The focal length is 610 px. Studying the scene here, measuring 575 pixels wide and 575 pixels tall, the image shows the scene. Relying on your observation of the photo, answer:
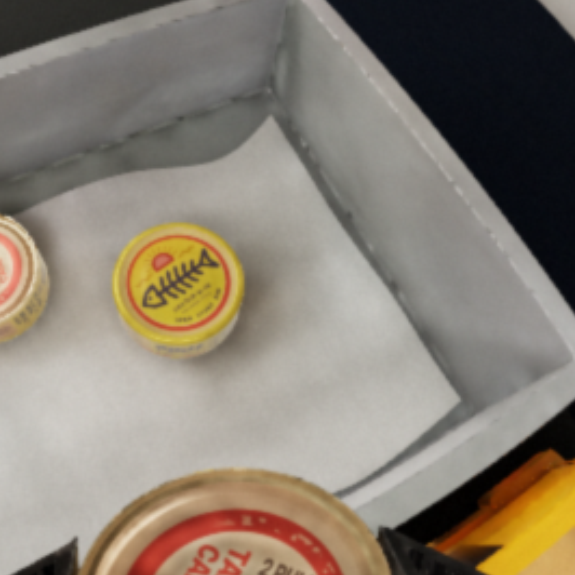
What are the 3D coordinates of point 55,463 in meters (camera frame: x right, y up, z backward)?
(-0.125, -0.105, -0.318)

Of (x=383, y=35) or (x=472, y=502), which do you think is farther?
(x=383, y=35)

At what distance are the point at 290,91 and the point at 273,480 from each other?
317 millimetres

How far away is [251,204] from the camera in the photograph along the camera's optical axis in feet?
1.30

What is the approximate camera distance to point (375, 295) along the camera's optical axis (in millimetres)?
386

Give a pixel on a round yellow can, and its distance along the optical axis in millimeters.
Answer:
(182, 305), 329 millimeters

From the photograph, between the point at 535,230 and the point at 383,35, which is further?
the point at 383,35

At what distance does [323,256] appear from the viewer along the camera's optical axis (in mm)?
390

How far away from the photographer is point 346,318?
37.7cm

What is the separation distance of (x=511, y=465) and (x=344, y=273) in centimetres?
16.7

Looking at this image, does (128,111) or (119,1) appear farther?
(119,1)

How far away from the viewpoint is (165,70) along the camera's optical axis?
0.35 m

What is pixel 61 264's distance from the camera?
0.36 m

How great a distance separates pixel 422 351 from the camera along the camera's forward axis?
37.7 cm

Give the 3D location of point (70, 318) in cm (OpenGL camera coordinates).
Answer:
(-12.9, -2.2, -34.9)

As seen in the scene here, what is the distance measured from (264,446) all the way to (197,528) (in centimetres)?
20.7

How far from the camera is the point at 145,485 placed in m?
0.32

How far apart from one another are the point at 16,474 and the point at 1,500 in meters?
0.02
